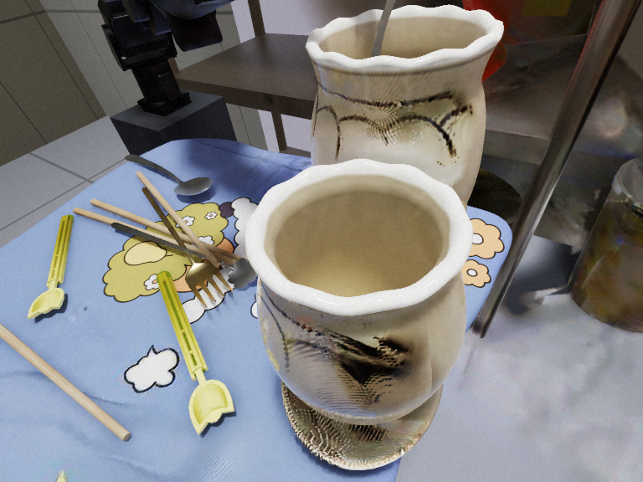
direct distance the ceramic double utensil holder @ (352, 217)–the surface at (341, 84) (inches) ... 2.3
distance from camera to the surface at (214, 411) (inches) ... 7.4
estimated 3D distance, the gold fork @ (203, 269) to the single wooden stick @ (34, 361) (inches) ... 4.8
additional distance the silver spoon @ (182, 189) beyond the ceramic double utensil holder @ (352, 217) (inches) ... 8.1
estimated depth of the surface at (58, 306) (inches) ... 10.1
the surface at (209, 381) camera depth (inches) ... 8.0
